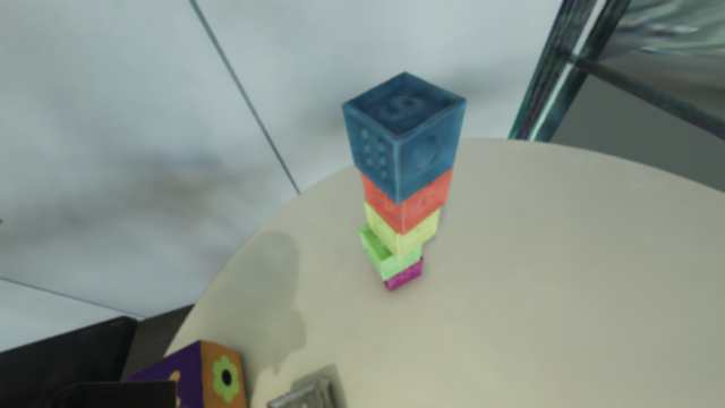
<question>distance camera the yellow cube located at (412, 241)</question>
<answer>Approx. 25.3 centimeters</answer>
<question>Say which is nearer to the lens: the magenta cube located at (401, 279) or the spot at pixel (395, 122).</question>
<answer>The spot at pixel (395, 122)</answer>
<question>Range to the spot at pixel (229, 353)?</question>
<answer>Approx. 29.6 centimeters</answer>
<question>Length of the straight line joining the spot at pixel (229, 370) and the yellow cube located at (412, 241)?</question>
<answer>Approx. 26.1 centimeters</answer>
<question>Less than 20 centimeters from the camera: is that where the spot at pixel (229, 370) is?</question>
<answer>No</answer>
<question>Let me know the depth of the spot at pixel (287, 390).</question>
<answer>Approx. 29.0 centimeters</answer>
